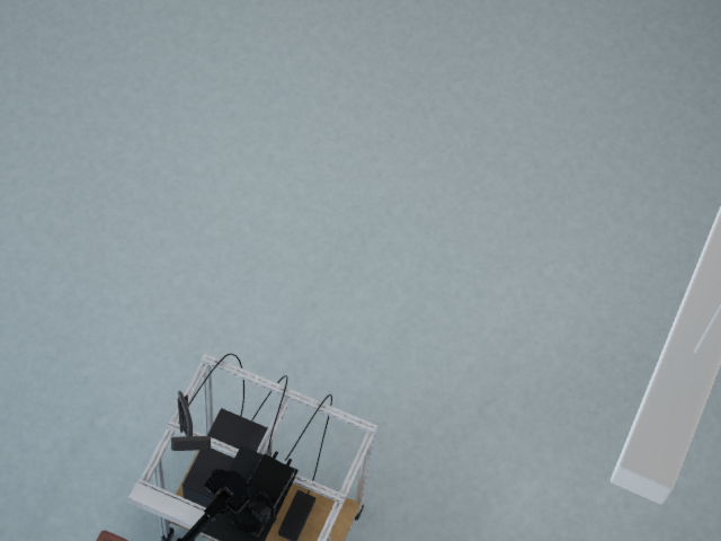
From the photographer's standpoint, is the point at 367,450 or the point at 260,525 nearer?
the point at 260,525

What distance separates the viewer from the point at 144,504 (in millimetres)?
4313

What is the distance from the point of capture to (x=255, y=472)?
14.081ft

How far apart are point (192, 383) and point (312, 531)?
0.669m

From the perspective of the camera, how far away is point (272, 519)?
4314 mm

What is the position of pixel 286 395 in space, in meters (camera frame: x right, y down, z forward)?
(-0.194, 0.328, 4.479)

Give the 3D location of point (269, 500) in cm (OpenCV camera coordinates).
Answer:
(-22.3, 56.8, 419.6)

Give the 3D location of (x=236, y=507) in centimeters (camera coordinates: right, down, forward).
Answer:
(-28.6, 54.4, 390.6)

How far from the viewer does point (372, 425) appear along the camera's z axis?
4.455m

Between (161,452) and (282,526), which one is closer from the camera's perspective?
(161,452)

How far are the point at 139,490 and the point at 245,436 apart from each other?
444 mm

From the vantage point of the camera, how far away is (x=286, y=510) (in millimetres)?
4911

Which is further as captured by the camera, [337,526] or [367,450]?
[337,526]

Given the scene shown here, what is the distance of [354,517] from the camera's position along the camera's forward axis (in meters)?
4.914

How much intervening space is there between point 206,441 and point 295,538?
92.4 centimetres

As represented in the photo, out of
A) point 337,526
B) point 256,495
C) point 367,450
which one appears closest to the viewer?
point 256,495

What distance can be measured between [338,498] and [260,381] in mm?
382

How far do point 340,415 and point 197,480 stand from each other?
1.512 feet

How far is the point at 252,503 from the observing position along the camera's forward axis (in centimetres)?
415.5

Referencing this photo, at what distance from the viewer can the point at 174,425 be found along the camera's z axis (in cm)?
442.6

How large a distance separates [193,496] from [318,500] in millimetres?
438

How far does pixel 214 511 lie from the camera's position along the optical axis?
12.841 feet

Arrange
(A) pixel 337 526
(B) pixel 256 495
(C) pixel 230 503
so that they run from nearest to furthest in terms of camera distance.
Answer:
1. (C) pixel 230 503
2. (B) pixel 256 495
3. (A) pixel 337 526
